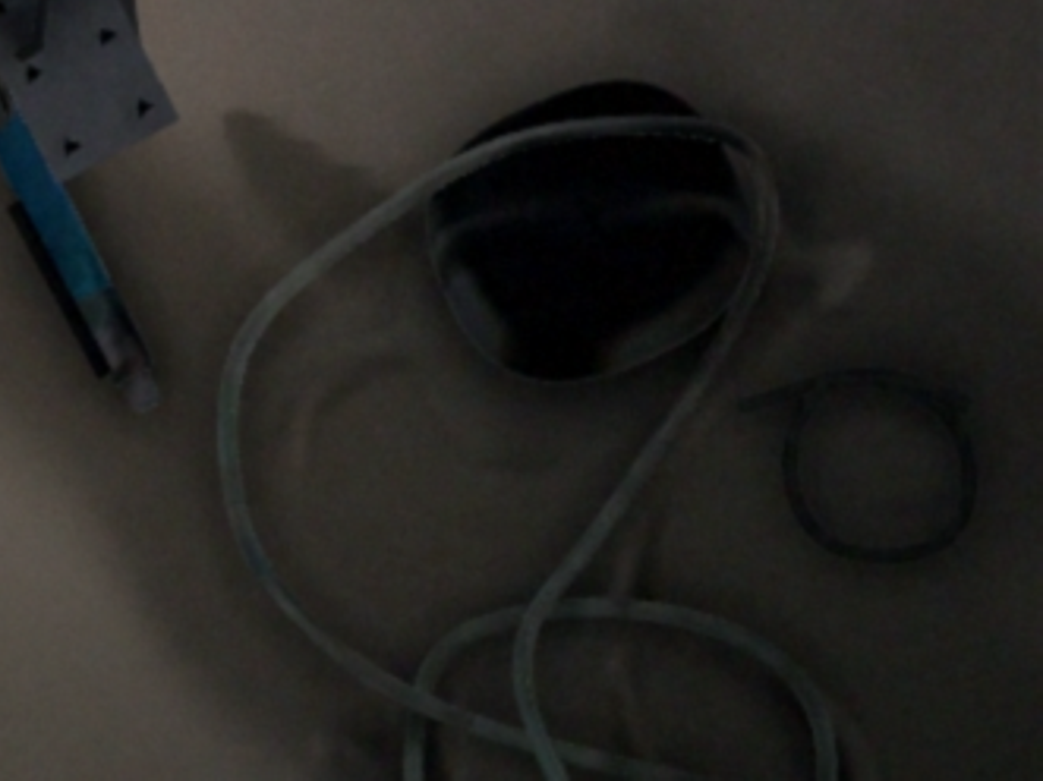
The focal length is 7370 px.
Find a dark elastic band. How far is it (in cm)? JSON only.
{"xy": [887, 379], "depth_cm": 156.7}
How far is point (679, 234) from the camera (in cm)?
155.3
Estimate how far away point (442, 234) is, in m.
1.561
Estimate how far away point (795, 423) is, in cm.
156.9
